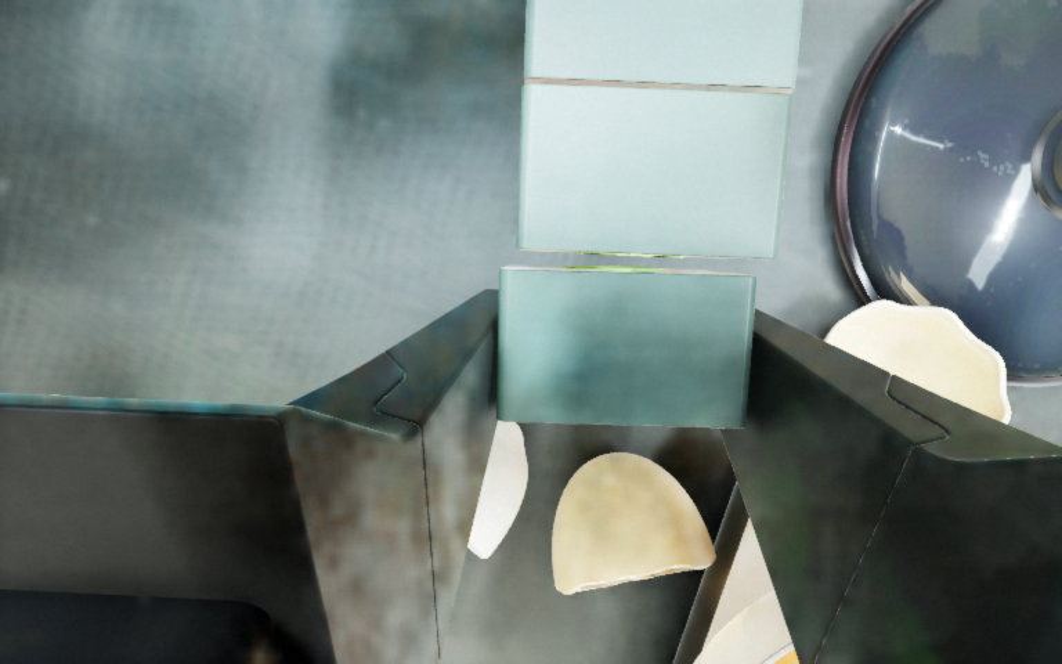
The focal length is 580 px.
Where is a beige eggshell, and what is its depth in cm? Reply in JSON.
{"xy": [620, 491], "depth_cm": 14.6}
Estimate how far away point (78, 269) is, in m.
0.17
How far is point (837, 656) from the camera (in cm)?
6.6
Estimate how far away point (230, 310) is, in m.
0.17
